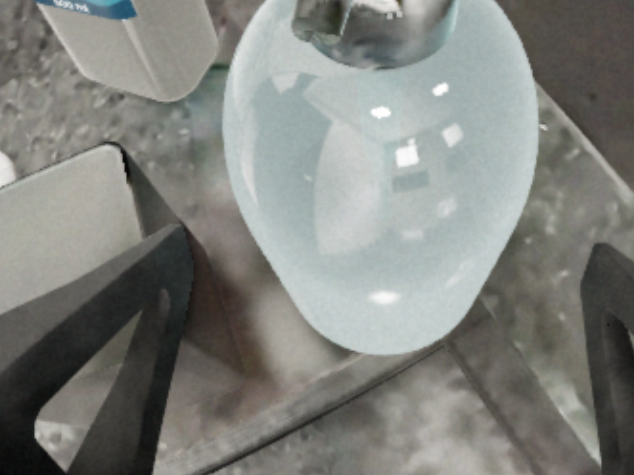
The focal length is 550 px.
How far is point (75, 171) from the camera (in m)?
0.142
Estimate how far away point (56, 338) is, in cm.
6.5
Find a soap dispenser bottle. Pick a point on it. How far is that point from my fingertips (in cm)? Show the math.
Where the fingertips would meet: at (387, 257), depth ≈ 11.6 cm
Soap dispenser bottle: at (332, 209), depth ≈ 9.7 cm
Ahead = object depth - fingertip depth = 9.7 - 11.6 = -1.9 cm
Right of the fingertips ≈ -1.0 cm
Down from the fingertips ≈ -1.2 cm
Straight-line distance = sqrt(ahead^2 + right^2 + down^2) = sqrt((-1.9)^2 + (-1.0)^2 + (-1.2)^2) = 2.5 cm
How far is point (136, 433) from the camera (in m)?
0.089
